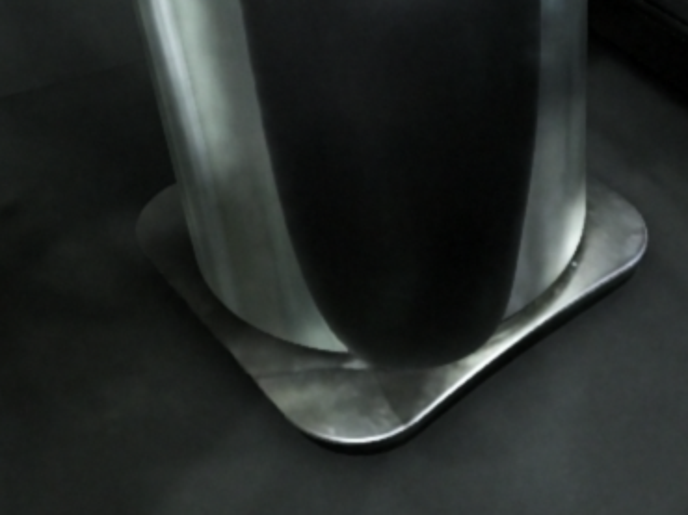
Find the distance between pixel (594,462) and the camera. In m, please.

I'd estimate 0.218 m.

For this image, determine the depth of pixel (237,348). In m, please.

Roughly 0.250 m from the viewpoint.

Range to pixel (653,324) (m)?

I'd say 0.251 m.

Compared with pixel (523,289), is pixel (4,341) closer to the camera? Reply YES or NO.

NO

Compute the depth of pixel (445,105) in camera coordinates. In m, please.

That's 0.082 m.

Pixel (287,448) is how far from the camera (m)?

Its depth is about 0.237 m.

